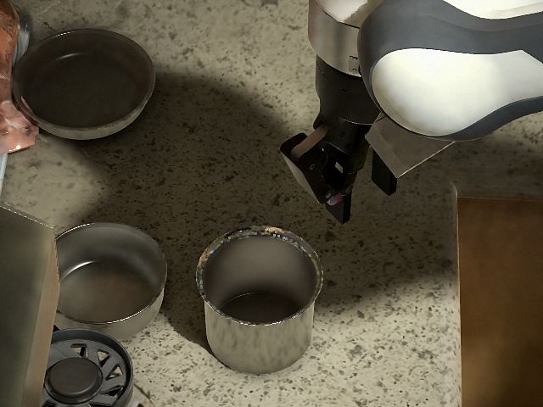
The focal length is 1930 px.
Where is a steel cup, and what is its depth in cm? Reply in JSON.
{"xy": [276, 295], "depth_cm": 167.2}
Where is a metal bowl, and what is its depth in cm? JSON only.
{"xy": [73, 97], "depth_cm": 182.2}
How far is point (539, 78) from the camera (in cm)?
110.2
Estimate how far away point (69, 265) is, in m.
1.686
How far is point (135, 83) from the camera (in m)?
1.836
